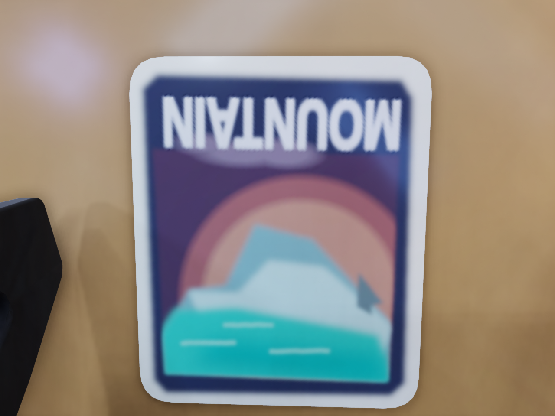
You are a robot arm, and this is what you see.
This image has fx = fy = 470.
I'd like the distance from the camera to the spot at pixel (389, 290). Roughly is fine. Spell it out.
Eight centimetres.
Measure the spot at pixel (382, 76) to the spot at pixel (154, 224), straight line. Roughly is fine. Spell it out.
Five centimetres.
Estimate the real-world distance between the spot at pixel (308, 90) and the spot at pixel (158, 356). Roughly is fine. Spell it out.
Five centimetres.
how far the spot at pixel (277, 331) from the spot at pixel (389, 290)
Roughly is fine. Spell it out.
Two centimetres.
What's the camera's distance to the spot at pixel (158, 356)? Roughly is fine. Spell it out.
Eight centimetres.
